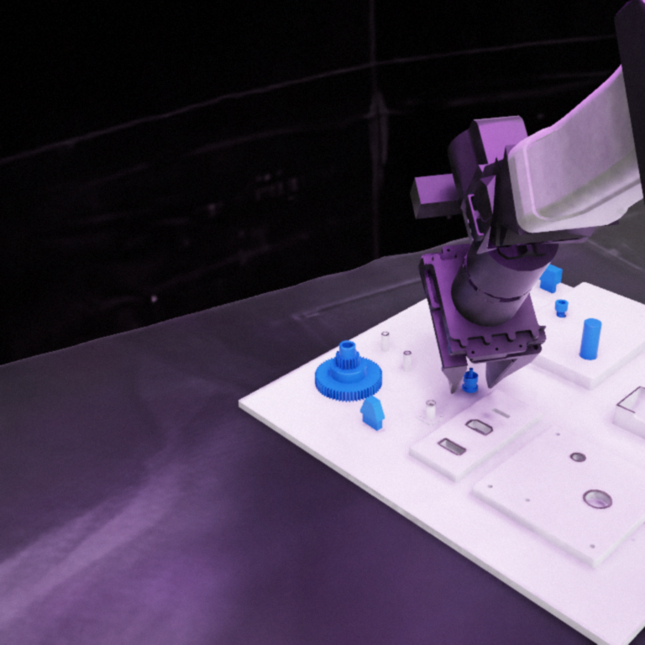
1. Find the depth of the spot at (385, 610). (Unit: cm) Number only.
61.9
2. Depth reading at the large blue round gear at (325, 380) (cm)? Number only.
82.5
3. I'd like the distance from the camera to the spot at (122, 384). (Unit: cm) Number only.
86.0
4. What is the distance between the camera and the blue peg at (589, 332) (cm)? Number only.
82.2
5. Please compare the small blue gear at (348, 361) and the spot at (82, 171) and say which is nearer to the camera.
small blue gear at (348, 361)
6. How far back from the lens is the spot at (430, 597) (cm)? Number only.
62.7
